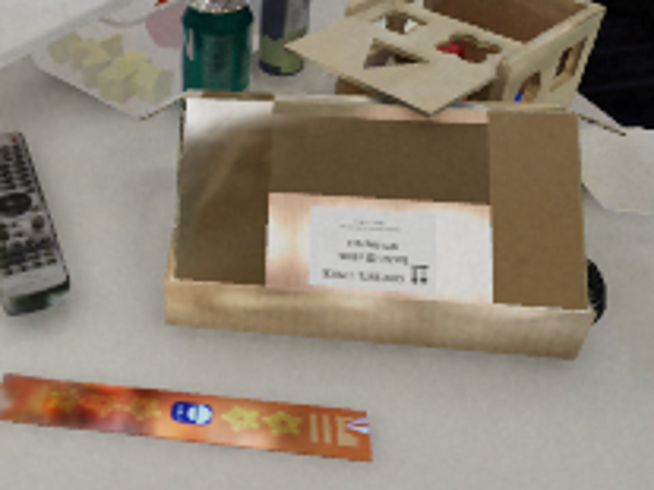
<question>When you look at this photo, can you tell me which of the two, the spot at (526,11) or the brown container located at (424,216), is positioned farther away from the camera that took it?</question>
<answer>The spot at (526,11).</answer>
<question>i need the depth for the orange strip located at (238,428)</question>
<answer>16.4 in.</answer>
<question>Camera distance of the wooden shape sorter located at (548,42)?</question>
<answer>20.5 in.</answer>
<question>need distance the brown container located at (424,216) to the wooden shape sorter located at (548,42)</question>
<answer>6.5 in.</answer>
<question>Which object has the greater depth, the spot at (434,181) or the spot at (541,17)?</question>
<answer>The spot at (541,17).</answer>
<question>What's farther from the viewpoint: the spot at (494,121) or the spot at (200,86)?</question>
<answer>The spot at (200,86).</answer>
